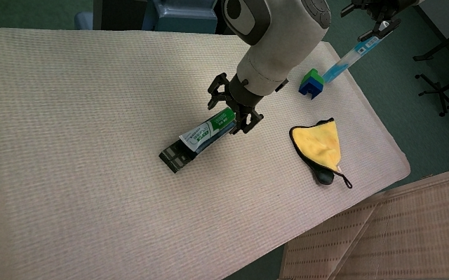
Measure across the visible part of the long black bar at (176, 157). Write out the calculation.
Actual span ≈ 6.2 cm
Edges: (168, 147), (183, 166)
Apparent span = sqrt((183 - 168)^2 + (166 - 147)^2) = 24 px
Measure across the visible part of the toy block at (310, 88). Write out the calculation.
Actual span ≈ 7.3 cm
Edges: (304, 95), (318, 81)
Apparent span = sqrt((318 - 304)^2 + (95 - 81)^2) = 20 px
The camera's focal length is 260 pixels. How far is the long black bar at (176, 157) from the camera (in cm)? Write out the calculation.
Distance from the camera = focal length * actual span / apparent span = 260 * 6.2 / 24 = 67.2 cm
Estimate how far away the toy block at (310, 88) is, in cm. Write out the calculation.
Distance from the camera = focal length * actual span / apparent span = 260 * 7.3 / 20 = 94.9 cm
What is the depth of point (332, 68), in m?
1.08
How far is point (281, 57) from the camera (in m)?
0.42
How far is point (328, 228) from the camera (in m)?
1.24
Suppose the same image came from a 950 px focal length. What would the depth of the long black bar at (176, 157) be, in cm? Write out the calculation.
Distance from the camera = focal length * actual span / apparent span = 950 * 6.2 / 24 = 245.4 cm
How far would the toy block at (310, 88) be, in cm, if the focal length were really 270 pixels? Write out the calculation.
Distance from the camera = focal length * actual span / apparent span = 270 * 7.3 / 20 = 98.5 cm
